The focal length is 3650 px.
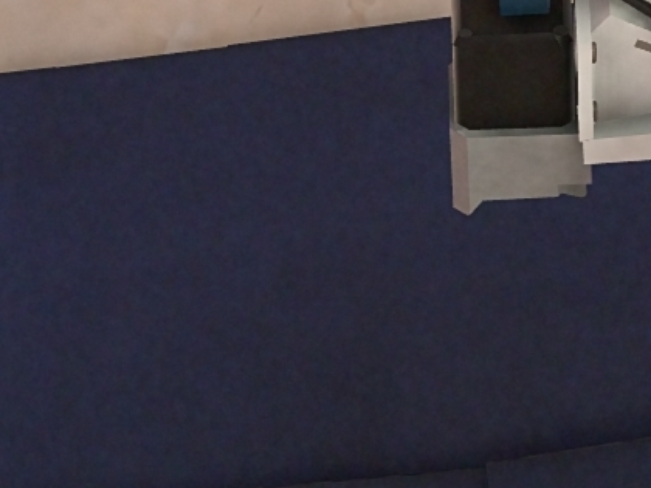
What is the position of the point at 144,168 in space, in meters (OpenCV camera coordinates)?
(-0.053, -0.022, 1.068)

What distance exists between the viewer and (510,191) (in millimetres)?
865

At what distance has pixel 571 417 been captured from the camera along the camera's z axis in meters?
1.016

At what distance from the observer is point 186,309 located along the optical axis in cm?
104.6

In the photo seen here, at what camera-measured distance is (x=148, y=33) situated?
109.5 cm

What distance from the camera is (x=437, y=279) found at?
1041 millimetres

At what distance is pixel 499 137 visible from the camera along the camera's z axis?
33.66 inches

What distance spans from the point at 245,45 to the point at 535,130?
0.789 ft

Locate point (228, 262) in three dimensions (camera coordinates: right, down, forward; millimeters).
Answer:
(-28, 5, 1051)

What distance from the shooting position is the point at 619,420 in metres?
1.014

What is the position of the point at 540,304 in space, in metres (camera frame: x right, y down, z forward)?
(0.061, 0.017, 1.033)

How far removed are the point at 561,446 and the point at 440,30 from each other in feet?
0.457

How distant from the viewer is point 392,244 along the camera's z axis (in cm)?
104.7

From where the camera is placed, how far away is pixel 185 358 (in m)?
1.039
